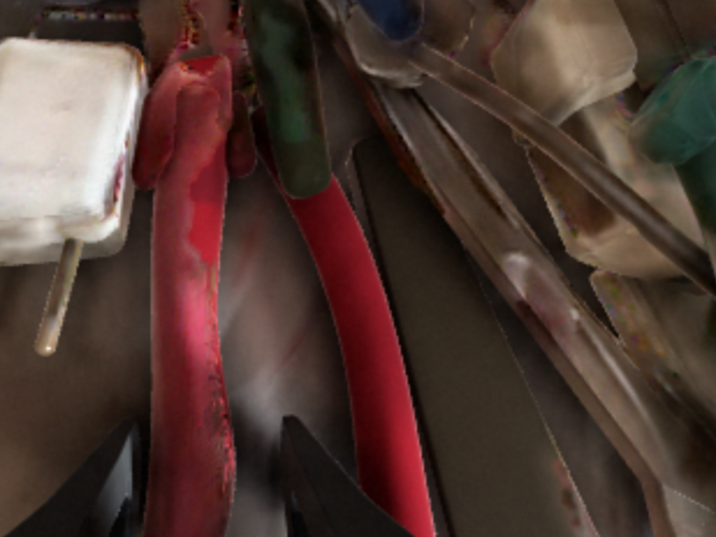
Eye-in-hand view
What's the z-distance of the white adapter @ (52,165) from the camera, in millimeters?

Around 98 millimeters.

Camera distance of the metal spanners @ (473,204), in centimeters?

Around 13.2 centimeters.

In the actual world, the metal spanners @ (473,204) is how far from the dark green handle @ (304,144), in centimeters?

Around 4.3 centimeters.

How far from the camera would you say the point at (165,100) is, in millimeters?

Around 114 millimeters.

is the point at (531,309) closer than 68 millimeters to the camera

No.

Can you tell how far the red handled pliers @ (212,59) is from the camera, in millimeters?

Around 123 millimeters.

